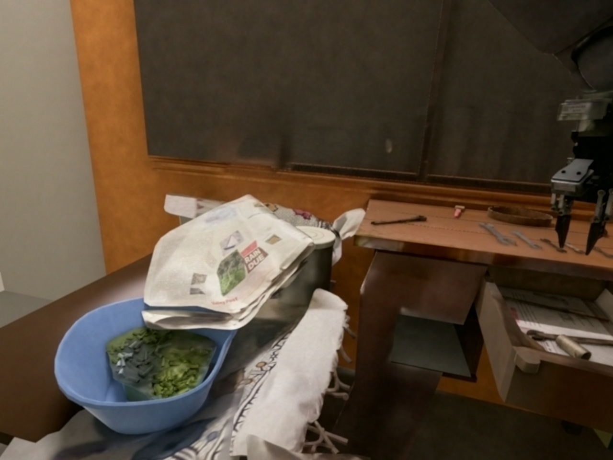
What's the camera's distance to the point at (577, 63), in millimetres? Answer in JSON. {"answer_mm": 486}
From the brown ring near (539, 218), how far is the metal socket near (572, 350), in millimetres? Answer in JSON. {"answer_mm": 547}
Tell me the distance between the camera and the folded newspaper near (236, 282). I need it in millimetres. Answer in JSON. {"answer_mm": 814}
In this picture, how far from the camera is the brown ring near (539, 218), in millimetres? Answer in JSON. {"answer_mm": 960}
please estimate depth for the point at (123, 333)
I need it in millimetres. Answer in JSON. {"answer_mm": 775}
